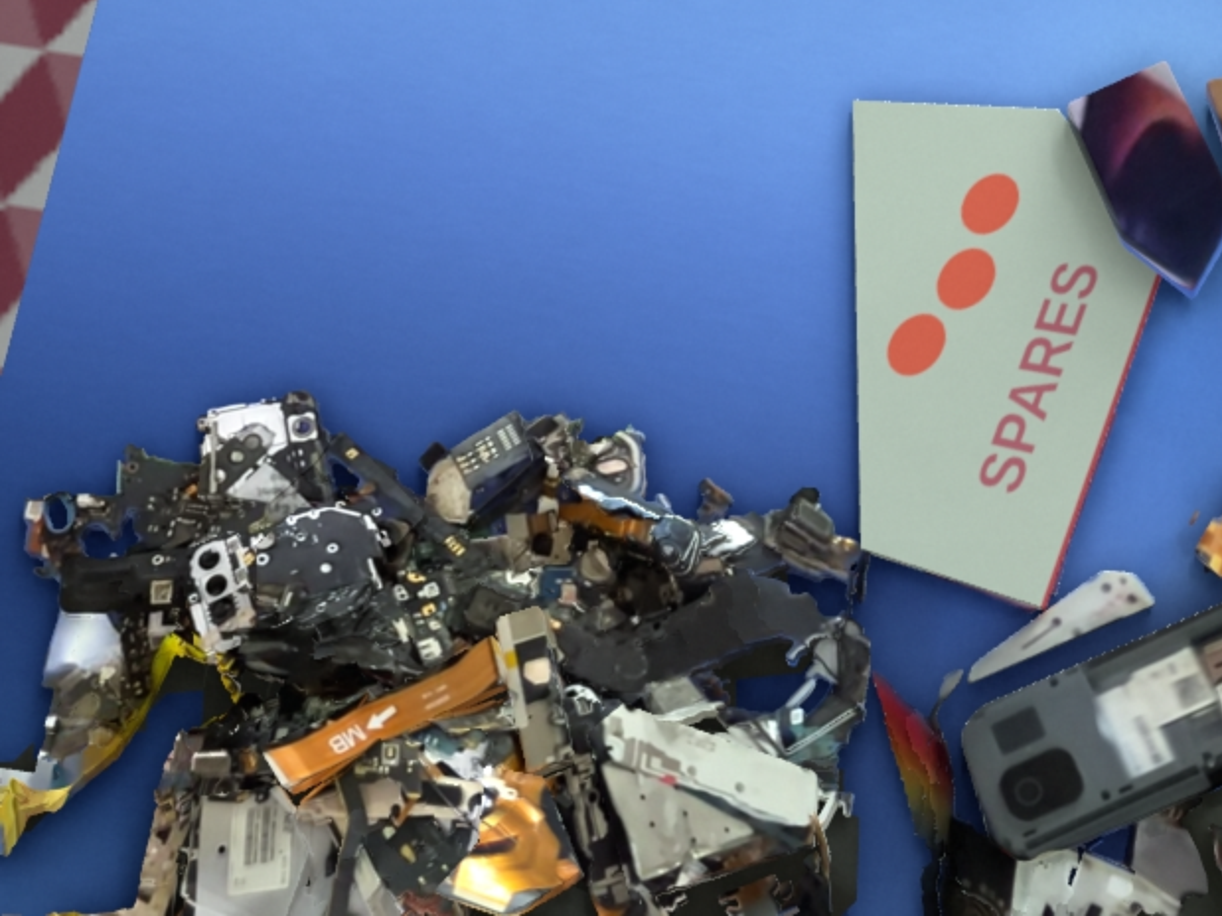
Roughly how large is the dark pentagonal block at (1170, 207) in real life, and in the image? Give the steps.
Actual size ~ 7.3 cm
Opposite edges: (1111, 84), (1205, 280)
Apparent size = sqrt((1205 - 1111)**2 + (280 - 84)**2) = 217 px
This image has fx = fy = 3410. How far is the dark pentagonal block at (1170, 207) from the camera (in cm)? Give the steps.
Depth = focal length * actual size / apparent size = 3410 * 7.3 / 217 = 114.7 cm
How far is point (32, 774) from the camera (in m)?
1.100
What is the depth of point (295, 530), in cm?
110.1
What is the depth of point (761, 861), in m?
1.051
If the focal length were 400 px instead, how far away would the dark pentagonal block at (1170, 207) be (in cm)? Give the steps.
Depth = focal length * actual size / apparent size = 400 * 7.3 / 217 = 13.5 cm
